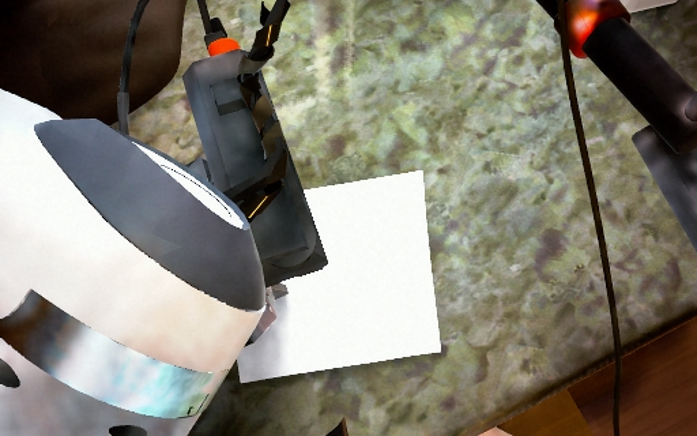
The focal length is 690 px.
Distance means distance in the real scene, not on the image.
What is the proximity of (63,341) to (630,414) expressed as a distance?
142.4 cm

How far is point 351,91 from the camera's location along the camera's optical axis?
620 millimetres

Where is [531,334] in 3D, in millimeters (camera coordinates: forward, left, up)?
(548, -146, -93)

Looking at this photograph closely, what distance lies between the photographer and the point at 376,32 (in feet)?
2.106

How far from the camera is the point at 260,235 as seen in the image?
0.355m

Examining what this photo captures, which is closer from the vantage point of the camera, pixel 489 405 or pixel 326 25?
pixel 489 405

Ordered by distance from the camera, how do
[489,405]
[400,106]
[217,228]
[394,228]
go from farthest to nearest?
1. [400,106]
2. [394,228]
3. [489,405]
4. [217,228]

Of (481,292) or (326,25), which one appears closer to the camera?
(481,292)

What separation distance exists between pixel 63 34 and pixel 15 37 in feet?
0.123

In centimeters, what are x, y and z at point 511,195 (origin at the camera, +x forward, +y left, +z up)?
(58.9, -13.9, 1.9)

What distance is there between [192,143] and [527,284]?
0.308m

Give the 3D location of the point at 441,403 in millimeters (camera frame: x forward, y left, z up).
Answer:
(528, -72, -143)

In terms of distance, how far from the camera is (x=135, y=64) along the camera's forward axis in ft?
1.961

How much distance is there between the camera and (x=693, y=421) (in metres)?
1.416

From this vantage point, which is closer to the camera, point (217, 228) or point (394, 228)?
point (217, 228)

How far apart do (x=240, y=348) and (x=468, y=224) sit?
35.4 cm

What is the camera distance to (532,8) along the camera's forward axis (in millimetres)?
655

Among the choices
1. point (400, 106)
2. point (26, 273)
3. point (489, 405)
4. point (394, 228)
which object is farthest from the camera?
point (400, 106)

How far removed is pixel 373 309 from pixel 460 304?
0.071 meters

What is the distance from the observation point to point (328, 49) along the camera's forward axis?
63.4 centimetres

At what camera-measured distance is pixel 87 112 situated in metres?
0.588

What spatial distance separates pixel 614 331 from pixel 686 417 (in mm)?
1198

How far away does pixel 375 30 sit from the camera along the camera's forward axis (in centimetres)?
64.2
